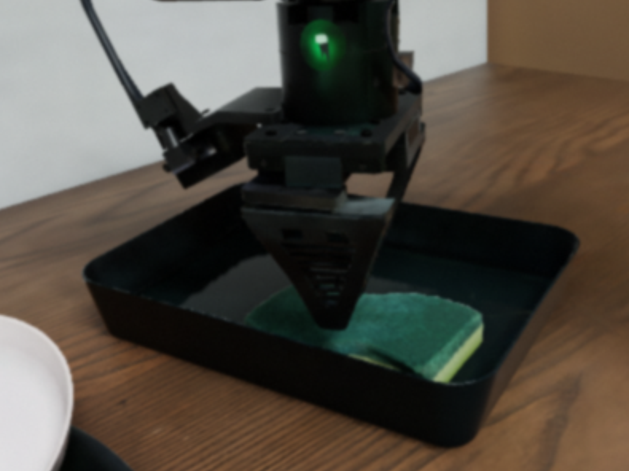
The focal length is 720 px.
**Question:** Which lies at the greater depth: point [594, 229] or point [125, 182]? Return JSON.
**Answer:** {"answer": "point [125, 182]"}

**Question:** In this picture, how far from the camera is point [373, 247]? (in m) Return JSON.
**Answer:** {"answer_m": 0.316}

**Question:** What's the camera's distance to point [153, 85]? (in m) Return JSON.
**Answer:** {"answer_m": 0.758}

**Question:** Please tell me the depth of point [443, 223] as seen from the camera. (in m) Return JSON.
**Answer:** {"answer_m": 0.492}

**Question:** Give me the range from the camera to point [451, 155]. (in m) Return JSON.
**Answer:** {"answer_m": 0.727}

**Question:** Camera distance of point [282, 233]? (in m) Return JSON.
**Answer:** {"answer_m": 0.325}

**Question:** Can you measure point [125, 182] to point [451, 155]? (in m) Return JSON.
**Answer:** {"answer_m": 0.333}

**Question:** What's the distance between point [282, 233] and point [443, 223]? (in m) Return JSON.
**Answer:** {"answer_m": 0.196}

